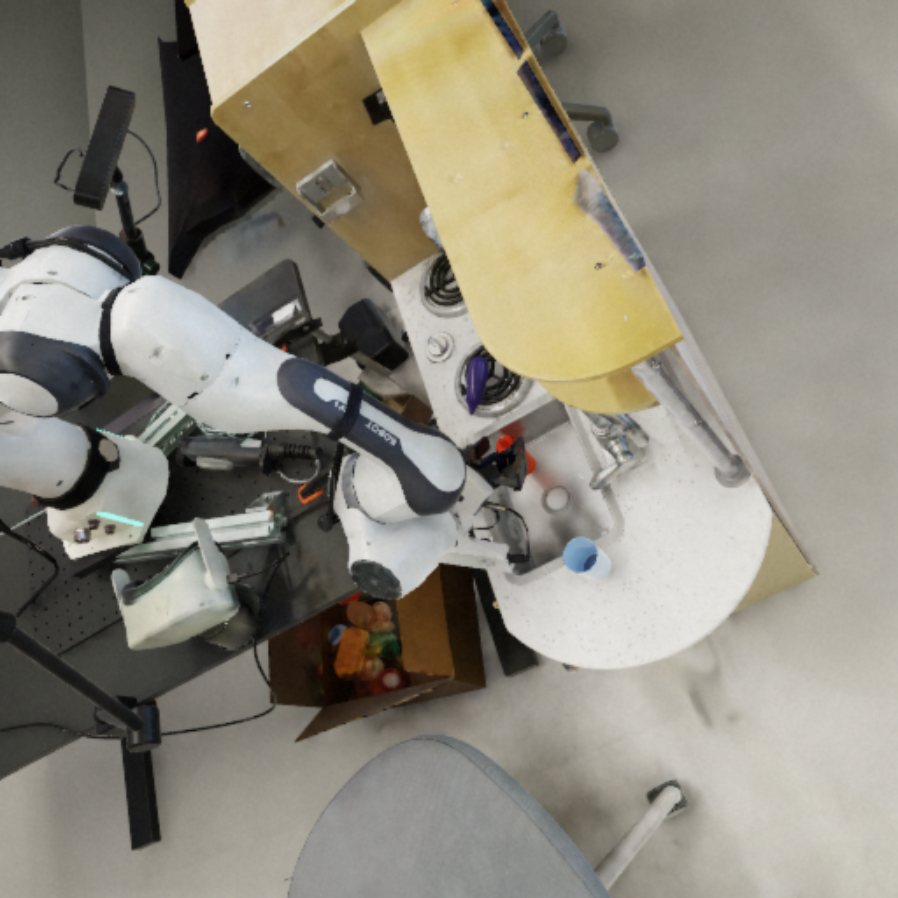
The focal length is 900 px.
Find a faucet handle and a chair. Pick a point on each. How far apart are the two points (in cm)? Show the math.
Faucet handle: pixel (621, 456), depth ≈ 117.7 cm
Chair: pixel (609, 139), depth ≈ 209.3 cm
Offset across the image ≈ 74.7 cm
Depth offset = 209.3 − 117.7 = 91.6 cm
Total distance = √(offset across the image² + depth offset²) = √(74.7² + 91.6²) = 118.2 cm
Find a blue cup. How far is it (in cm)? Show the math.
Position in the image: (586, 553)
Edge pixels: (568, 542), (604, 578)
Span in the image = √((604 − 568)² + (578 − 542)²) = 51 px
Physical span ≈ 6.9 cm
Distance from the camera = focal length × physical span ÷ span in the image = 900 × 6.9 ÷ 51 = 121.8 cm
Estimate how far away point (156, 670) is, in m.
1.333
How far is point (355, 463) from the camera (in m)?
1.058
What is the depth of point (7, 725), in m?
1.452
